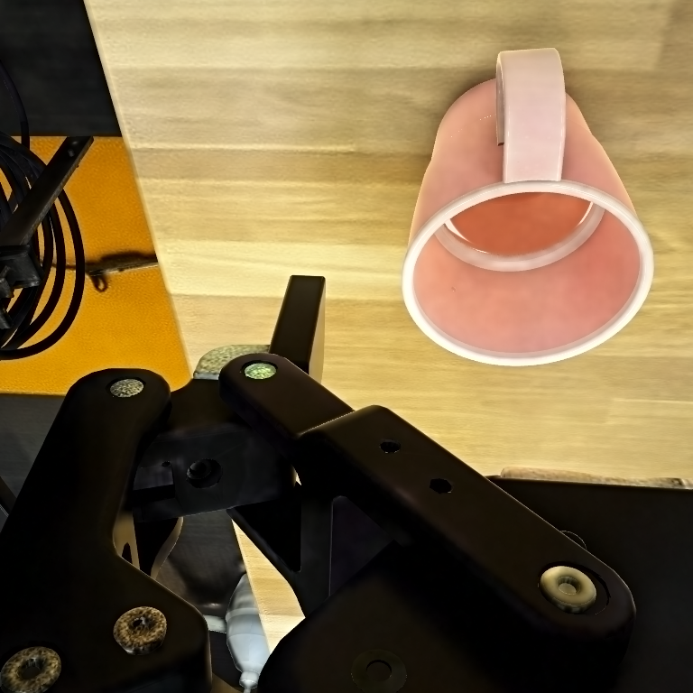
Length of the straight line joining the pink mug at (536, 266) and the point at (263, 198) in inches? 3.8
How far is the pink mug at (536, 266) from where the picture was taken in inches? 9.3
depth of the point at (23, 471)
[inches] 70.4
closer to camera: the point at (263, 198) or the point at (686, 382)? point at (263, 198)
